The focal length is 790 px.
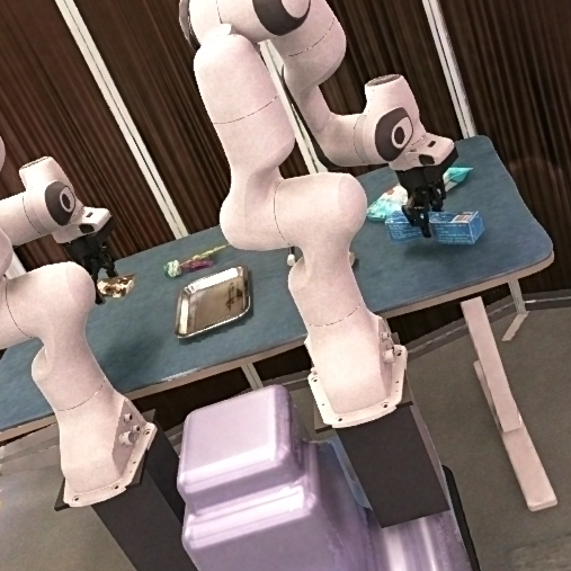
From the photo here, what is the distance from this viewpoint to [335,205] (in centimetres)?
119.8

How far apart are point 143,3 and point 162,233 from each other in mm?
669

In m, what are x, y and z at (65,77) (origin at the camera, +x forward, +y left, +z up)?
(2.158, 0.601, 0.570)

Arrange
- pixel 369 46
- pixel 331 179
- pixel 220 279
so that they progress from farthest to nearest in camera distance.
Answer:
pixel 369 46 > pixel 220 279 > pixel 331 179

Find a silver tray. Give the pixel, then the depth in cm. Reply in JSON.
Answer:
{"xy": [205, 295], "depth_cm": 190.7}

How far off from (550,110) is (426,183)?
31.90 inches

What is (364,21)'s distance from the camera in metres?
2.10

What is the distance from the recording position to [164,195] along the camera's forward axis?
7.711 feet

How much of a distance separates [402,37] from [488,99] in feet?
0.98

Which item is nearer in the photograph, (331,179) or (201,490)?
(331,179)

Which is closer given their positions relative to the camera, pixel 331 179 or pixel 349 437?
pixel 331 179

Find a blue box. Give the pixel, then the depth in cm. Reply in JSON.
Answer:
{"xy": [449, 228], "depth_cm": 159.4}

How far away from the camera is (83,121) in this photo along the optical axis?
7.261 ft

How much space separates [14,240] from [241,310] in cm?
50.8

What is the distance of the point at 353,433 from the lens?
1.44 metres

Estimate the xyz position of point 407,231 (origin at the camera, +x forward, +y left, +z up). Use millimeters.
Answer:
(1672, -257, 114)

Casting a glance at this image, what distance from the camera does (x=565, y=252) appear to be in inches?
94.62

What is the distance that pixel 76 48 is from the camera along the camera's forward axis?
2142 mm

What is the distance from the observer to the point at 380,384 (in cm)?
131.5
